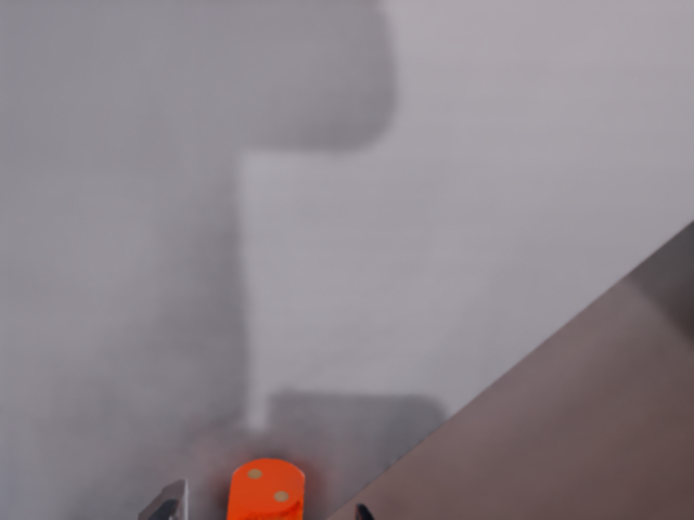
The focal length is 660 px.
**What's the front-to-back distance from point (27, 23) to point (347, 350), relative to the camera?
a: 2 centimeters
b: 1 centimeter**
a

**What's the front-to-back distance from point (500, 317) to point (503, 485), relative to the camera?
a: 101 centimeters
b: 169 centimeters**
a

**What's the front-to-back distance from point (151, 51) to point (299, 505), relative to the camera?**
2 centimeters.

